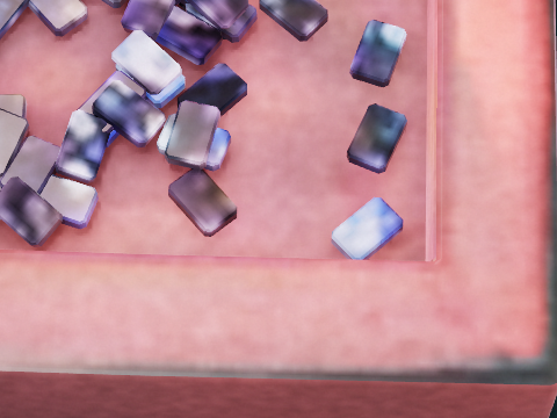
the spot at pixel <111, 285> depth	49.5 cm
est. distance the spot at pixel <520, 246> to the spot at pixel <259, 271>	5.1 cm
distance camera to the spot at pixel <301, 237>	51.6 cm
the spot at pixel <259, 271> camera range	49.7 cm
the spot at pixel <413, 19> camera distance	53.8 cm
camera range to the spot at pixel <381, 22>	53.4 cm
